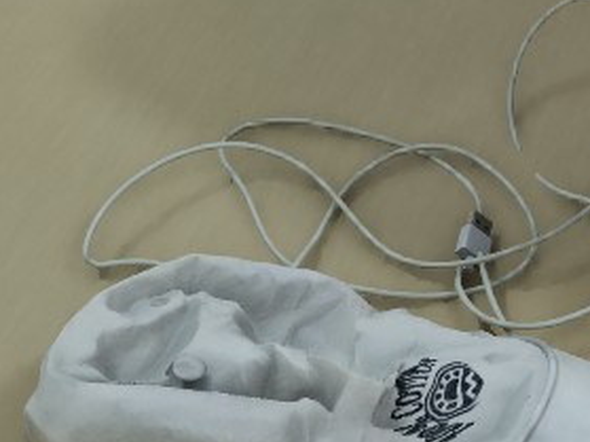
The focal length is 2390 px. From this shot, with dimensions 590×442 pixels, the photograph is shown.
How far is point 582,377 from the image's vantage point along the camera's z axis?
97.9cm

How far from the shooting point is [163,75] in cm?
124.5

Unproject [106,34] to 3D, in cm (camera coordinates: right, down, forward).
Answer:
(-10.0, -9.9, 127.3)

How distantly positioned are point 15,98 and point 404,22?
210 mm

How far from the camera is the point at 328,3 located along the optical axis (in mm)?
1288

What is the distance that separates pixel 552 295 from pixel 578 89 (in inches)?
6.14

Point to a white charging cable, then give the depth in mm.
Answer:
[470, 259], 1104 mm

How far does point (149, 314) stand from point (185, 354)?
3.1 cm

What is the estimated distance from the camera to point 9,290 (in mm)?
1124

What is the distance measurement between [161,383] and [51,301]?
0.416ft

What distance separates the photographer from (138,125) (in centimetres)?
121.4

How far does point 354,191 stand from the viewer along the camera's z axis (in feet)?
3.834

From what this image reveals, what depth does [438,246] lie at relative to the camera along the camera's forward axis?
113.6 cm

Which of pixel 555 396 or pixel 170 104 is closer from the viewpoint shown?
pixel 555 396

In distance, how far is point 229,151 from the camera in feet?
3.923

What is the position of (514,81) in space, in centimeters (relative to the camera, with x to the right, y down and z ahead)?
(11.1, -7.1, 120.5)
